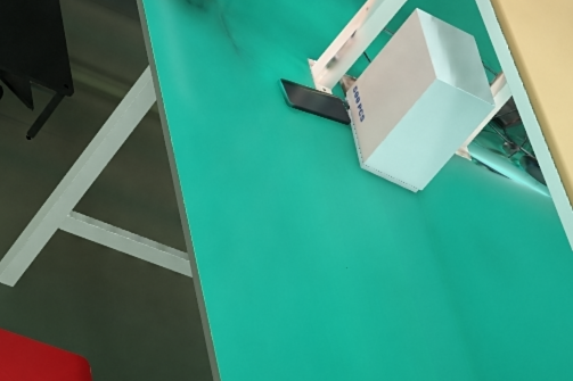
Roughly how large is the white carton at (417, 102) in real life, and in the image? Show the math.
Physical span ≈ 34.9 cm
Edges: (363, 168), (473, 36)
Span in the image = √((473 − 363)² + (168 − 36)²) = 172 px
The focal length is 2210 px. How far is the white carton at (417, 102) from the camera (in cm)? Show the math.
Distance from the camera = focal length × physical span / span in the image = 2210 × 34.9 / 172 = 448.4 cm
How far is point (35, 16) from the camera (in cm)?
488.2
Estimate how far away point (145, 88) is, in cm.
432.5
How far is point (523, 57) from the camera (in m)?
3.88
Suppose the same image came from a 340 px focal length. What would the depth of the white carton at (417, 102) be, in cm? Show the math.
Distance from the camera = focal length × physical span / span in the image = 340 × 34.9 / 172 = 69.0 cm
